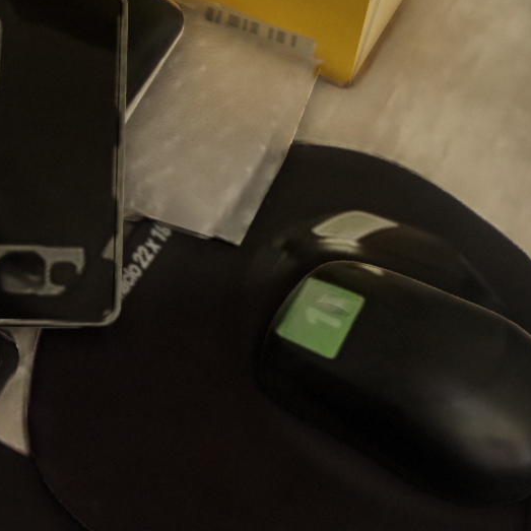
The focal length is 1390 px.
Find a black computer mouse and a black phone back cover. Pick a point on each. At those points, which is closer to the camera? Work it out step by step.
Black computer mouse: pixel (375, 364), depth ≈ 44.6 cm
Black phone back cover: pixel (18, 90), depth ≈ 51.3 cm
Comparison: 44.6 < 51.3
Closer to the camera: black computer mouse
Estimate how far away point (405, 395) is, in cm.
44.0
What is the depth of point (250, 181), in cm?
52.1
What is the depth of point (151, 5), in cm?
54.9
